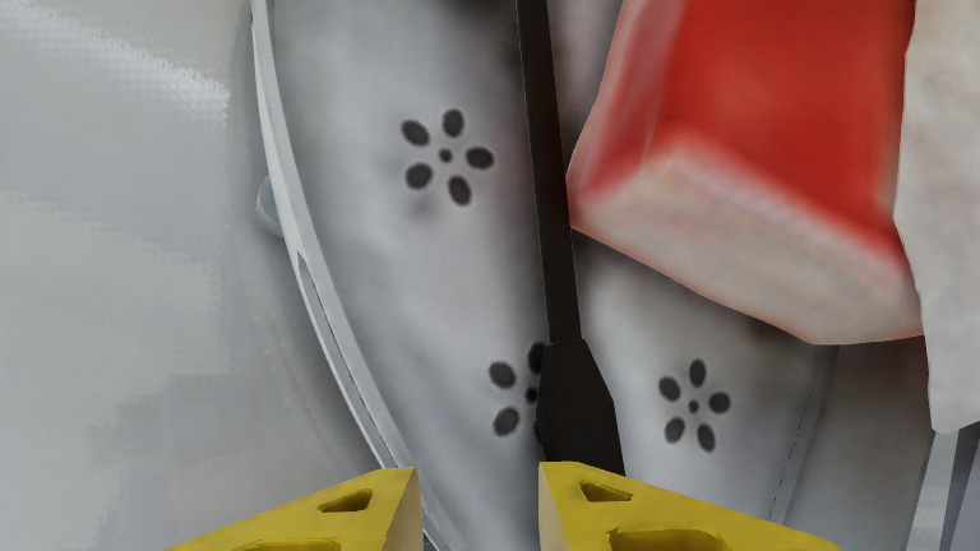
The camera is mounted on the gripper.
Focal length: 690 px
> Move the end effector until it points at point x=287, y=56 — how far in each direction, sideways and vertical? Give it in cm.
Pointing the fingers straight at point x=287, y=56 calls for a shift of 4.3 cm left and 4.3 cm up.
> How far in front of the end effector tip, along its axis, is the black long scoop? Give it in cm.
Measured along the approach axis, the fingertips are short of the black long scoop by 5.7 cm.
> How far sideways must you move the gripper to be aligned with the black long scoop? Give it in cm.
Laterally, the black long scoop lies away from the gripper tips by 2.6 cm right.
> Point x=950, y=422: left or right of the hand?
In the photo, point x=950, y=422 is found to the right of the gripper.
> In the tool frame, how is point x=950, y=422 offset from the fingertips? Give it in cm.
In the end effector's own frame, reaching point x=950, y=422 takes a move of 10.1 cm right, 2.5 cm down and 4.5 cm forward.
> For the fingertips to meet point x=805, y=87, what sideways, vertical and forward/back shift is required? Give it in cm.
The three-part move needed to put the fingertips on point x=805, y=87 is 7.3 cm right, 3.8 cm up and 8.3 cm forward.
